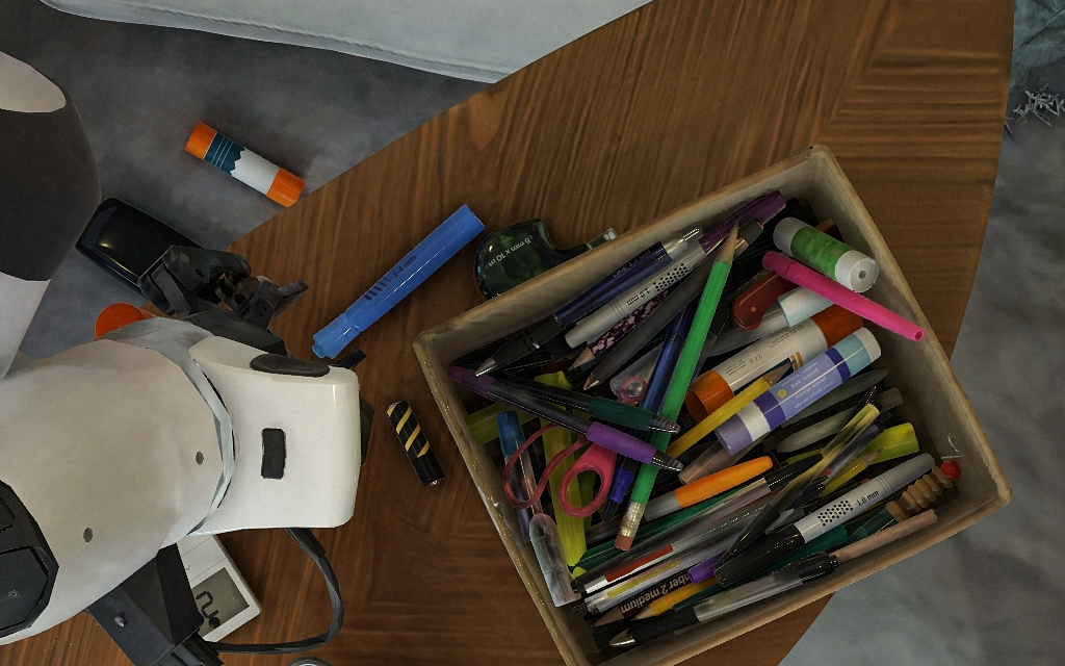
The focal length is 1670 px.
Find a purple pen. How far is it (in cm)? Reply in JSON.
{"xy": [533, 404], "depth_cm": 87.8}
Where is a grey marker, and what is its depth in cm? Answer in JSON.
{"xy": [609, 314], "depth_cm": 87.6}
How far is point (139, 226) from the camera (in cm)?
141.6
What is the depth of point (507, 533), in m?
0.825
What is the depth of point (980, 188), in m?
0.935
